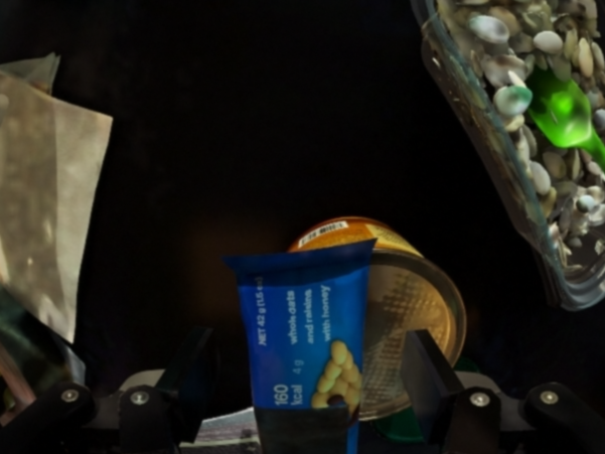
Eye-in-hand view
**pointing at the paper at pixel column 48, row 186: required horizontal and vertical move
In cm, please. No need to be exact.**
17 left / 5 up

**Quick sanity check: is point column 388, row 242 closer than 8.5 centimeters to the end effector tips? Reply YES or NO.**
YES.

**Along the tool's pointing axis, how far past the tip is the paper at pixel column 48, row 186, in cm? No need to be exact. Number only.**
5

